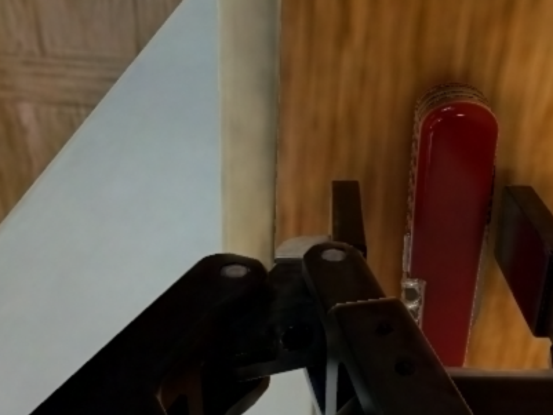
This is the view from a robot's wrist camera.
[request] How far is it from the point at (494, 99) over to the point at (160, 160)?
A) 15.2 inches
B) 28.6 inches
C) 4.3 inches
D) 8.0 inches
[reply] D)
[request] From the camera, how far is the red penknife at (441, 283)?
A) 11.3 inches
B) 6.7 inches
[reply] B)
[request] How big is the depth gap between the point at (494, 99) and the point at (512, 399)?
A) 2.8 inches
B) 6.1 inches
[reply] A)
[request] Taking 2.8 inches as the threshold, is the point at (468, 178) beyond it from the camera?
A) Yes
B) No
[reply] A)
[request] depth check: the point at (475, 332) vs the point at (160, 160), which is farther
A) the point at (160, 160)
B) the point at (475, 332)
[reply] A)
